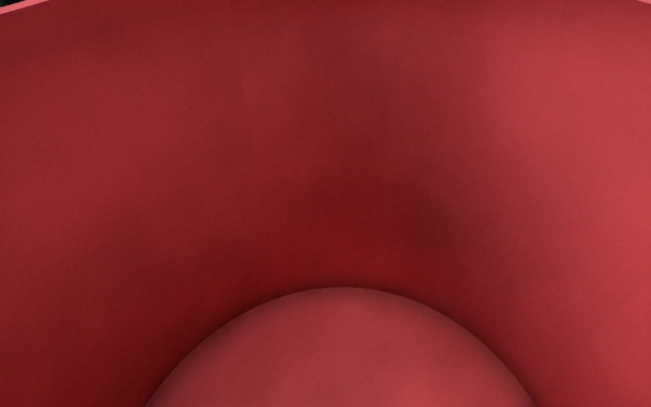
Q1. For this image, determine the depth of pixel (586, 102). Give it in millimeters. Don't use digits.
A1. Sixty-nine millimetres.

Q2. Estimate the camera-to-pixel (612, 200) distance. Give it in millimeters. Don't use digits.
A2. Seventy-two millimetres.

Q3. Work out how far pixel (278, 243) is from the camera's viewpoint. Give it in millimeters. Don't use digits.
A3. One hundred five millimetres.

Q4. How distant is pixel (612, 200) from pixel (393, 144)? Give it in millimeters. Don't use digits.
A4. Forty millimetres.

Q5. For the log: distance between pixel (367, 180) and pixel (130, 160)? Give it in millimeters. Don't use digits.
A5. Forty-eight millimetres.

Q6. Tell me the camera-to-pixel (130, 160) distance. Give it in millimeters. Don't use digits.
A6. Seventy-three millimetres.

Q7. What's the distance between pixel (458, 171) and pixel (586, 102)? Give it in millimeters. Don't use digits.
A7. Twenty-six millimetres.

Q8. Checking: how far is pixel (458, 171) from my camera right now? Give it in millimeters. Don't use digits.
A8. Eighty-nine millimetres.

